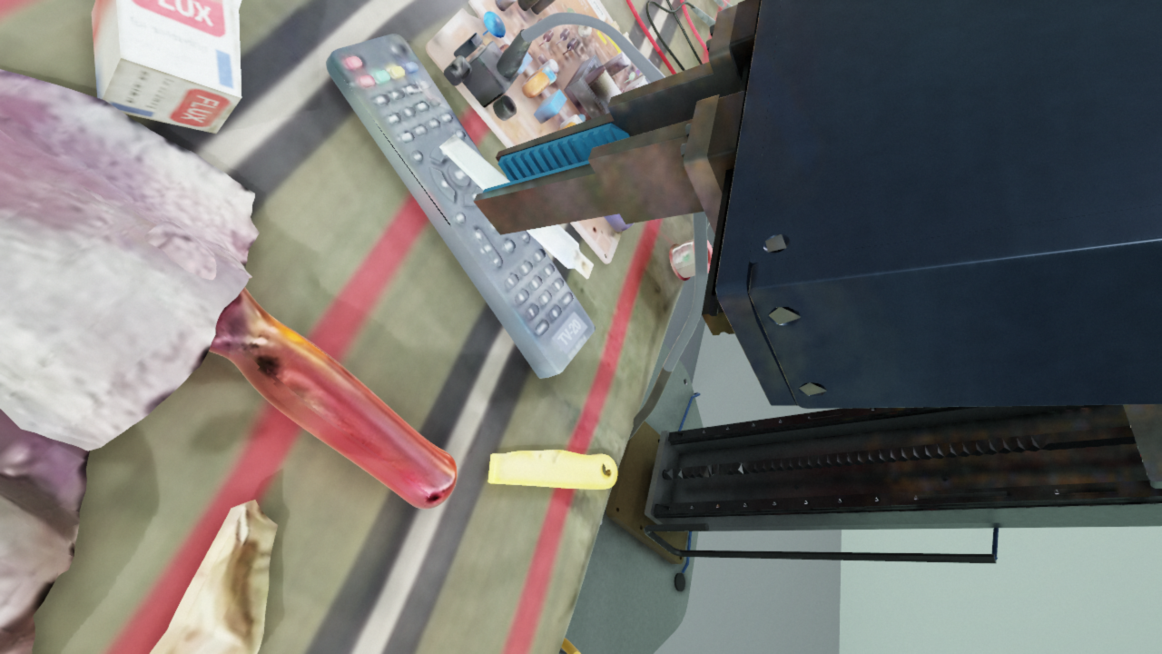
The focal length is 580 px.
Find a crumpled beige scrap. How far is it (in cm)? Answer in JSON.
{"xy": [237, 610], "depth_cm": 17.3}
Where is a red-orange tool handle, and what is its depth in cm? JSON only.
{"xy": [285, 370], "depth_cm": 18.1}
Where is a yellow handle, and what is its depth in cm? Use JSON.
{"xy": [571, 464], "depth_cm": 29.4}
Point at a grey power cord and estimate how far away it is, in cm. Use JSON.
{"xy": [522, 40], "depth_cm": 27.9}
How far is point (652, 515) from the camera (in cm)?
83.2
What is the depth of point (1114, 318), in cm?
8.6
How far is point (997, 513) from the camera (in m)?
0.583
